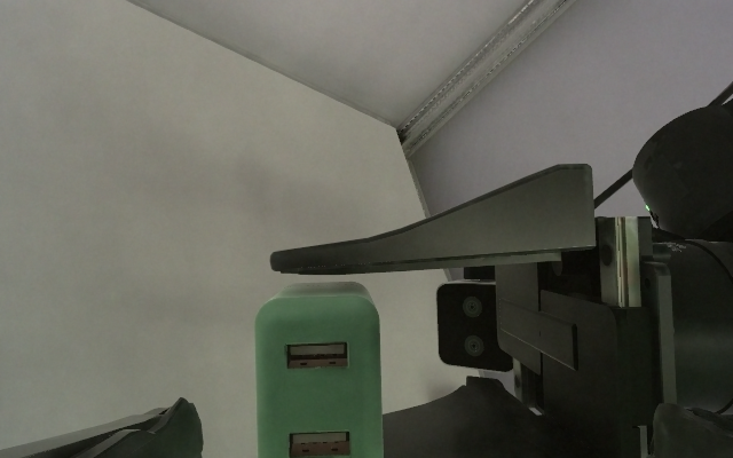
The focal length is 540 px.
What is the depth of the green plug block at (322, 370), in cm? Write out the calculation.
Physical size ≈ 2.6 cm
Endpoints: (255, 372), (381, 369)
Size in the image = √((381 − 255)² + (372 − 369)²) = 126 px
Distance from the camera = focal length × physical size / size in the image = 540 × 2.6 / 126 = 11.1 cm
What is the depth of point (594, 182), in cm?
53.5
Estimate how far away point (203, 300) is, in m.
0.351
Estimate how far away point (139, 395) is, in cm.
29.0
